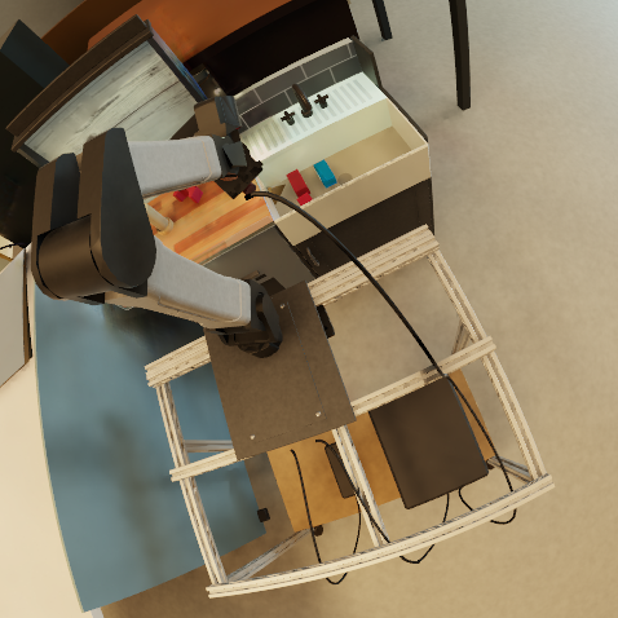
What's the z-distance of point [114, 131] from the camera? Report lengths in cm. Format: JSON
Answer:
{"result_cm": 24.6}
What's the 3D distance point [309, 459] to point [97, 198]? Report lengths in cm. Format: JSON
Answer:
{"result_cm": 85.4}
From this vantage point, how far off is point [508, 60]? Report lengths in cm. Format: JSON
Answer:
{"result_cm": 130.3}
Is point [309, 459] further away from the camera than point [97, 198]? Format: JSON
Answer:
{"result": true}
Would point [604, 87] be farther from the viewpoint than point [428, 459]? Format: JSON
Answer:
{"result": true}
